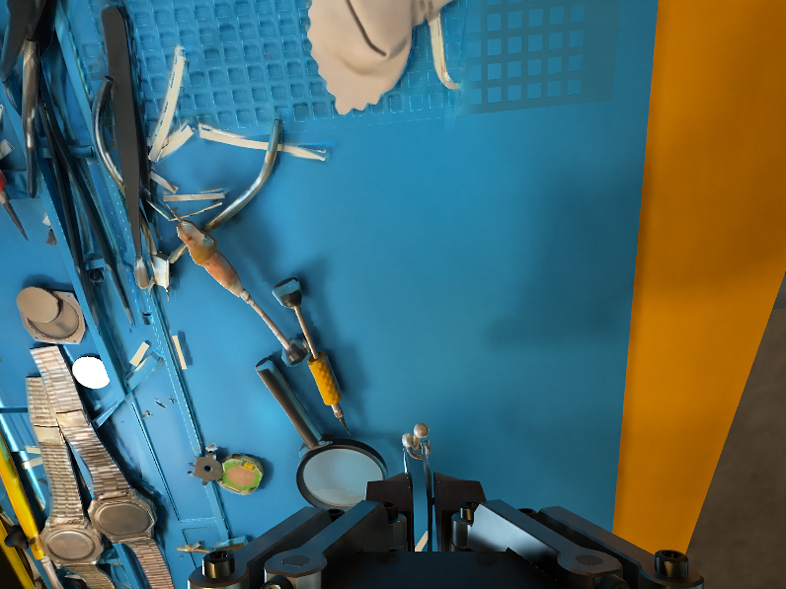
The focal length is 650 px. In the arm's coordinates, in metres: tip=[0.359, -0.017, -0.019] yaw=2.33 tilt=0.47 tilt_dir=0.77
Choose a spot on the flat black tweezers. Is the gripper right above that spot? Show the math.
Flat black tweezers: pixel (126, 110)
Going straight down, the gripper lands at: (415, 443)
Offset right in the image ≈ -0.117 m
Offset up in the image ≈ 0.105 m
Image right, in the arm's axes = (cos(yaw), sin(yaw)) = (cos(2.33), sin(2.33)) = (-0.688, 0.725)
Image up, in the arm's axes = (-sin(yaw), cos(yaw)) = (-0.725, -0.688)
Move = offset right * image right + offset up * image up = -0.117 * (-0.688, 0.725) + 0.105 * (-0.725, -0.688) = (0.004, -0.157) m
Target = tip + move = (0.359, -0.017) + (0.004, -0.157) = (0.363, -0.174) m
Length of the move = sqrt(0.004^2 + (-0.157)^2) = 0.157 m
Lined up (within 0.02 m)? 0.157 >= 0.02, so no
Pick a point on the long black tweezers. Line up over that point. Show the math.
Long black tweezers: pixel (62, 170)
Going straight down, the gripper lands at: (415, 443)
Offset right in the image ≈ -0.148 m
Offset up in the image ≈ 0.081 m
Image right, in the arm's axes = (cos(yaw), sin(yaw)) = (cos(2.33), sin(2.33)) = (-0.688, 0.725)
Image up, in the arm's axes = (-sin(yaw), cos(yaw)) = (-0.725, -0.688)
Move = offset right * image right + offset up * image up = -0.148 * (-0.688, 0.725) + 0.081 * (-0.725, -0.688) = (0.043, -0.163) m
Target = tip + move = (0.359, -0.017) + (0.043, -0.163) = (0.402, -0.180) m
Length of the move = sqrt(0.043^2 + (-0.163)^2) = 0.169 m
Lined up before moving (within 0.02 m)? 0.169 >= 0.02, so no
